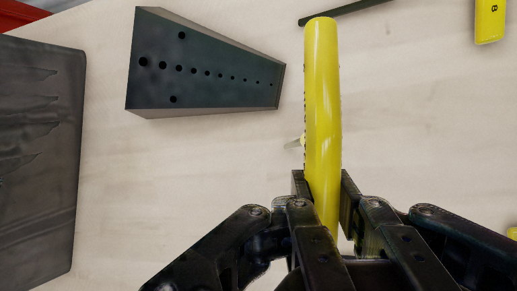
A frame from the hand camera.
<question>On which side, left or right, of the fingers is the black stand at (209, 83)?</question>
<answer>Looks like left.</answer>
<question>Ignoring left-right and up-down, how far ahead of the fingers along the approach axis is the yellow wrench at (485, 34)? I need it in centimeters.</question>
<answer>About 12.8 cm.</answer>
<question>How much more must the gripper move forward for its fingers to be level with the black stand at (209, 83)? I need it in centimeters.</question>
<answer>Approximately 20.8 cm.</answer>
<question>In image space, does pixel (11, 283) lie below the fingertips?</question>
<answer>Yes.</answer>
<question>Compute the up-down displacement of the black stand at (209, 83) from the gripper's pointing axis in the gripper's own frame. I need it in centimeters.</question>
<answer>A correction of 3.3 cm up.</answer>
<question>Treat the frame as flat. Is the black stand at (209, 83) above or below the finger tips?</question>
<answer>In the frame, the black stand at (209, 83) is above the finger tips.</answer>
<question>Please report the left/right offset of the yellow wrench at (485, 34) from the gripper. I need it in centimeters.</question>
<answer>16.9 cm to the right or so.</answer>
